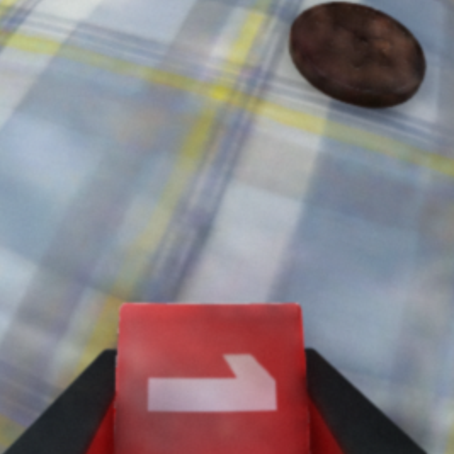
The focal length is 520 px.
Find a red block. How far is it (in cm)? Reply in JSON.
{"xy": [203, 371], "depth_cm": 7.6}
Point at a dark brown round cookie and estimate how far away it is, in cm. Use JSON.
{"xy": [369, 65], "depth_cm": 14.9}
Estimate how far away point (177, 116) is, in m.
0.144
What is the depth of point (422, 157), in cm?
14.0
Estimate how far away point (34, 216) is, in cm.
13.0
